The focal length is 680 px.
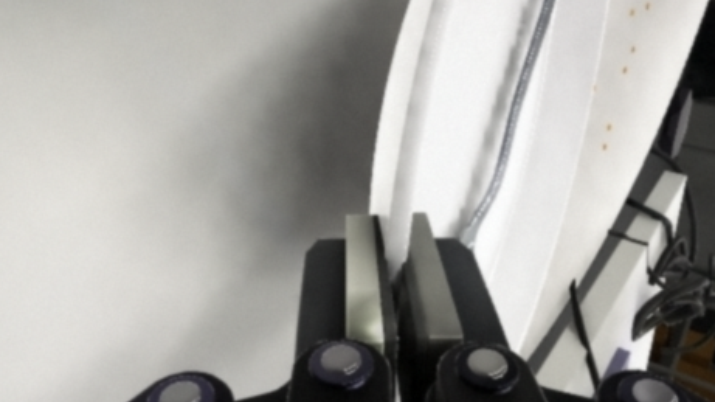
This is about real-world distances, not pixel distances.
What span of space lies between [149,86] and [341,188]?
0.089 meters

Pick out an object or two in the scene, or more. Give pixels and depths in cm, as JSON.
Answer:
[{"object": "silver spoon", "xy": [475, 224], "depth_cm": 19.2}]

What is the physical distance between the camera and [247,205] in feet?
0.602

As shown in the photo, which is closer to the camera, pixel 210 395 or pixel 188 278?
pixel 210 395

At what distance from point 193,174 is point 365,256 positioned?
6.9 centimetres

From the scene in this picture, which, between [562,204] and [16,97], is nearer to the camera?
[16,97]

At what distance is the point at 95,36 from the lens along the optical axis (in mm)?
129

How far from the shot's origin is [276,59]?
0.176 metres

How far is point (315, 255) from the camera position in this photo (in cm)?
11.6

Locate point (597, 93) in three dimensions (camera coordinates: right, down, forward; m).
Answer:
(0.161, -0.072, 0.459)

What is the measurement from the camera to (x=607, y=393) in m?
0.082

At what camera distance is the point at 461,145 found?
177 mm

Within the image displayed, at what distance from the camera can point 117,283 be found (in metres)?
0.153

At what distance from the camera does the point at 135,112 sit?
14.3 cm

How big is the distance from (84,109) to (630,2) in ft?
1.409

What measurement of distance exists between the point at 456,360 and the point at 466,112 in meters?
0.100

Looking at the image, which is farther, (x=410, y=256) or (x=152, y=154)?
(x=152, y=154)

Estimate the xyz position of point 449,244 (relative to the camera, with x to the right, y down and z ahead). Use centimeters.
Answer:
(1.6, 0.7, 12.0)
